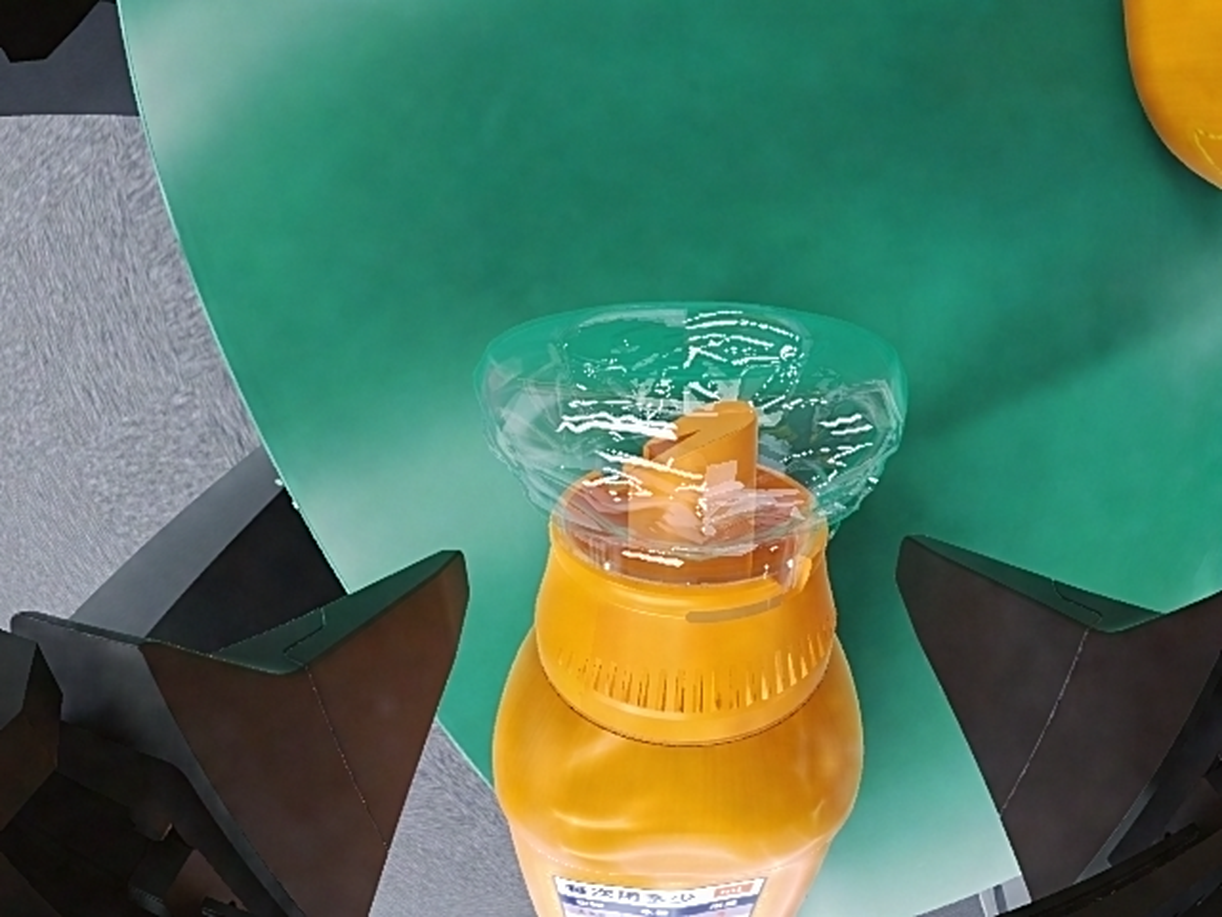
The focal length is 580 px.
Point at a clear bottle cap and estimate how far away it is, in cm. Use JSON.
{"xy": [640, 388], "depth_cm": 6.0}
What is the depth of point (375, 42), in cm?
9.2
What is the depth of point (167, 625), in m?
0.220
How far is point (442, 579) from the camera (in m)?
0.094
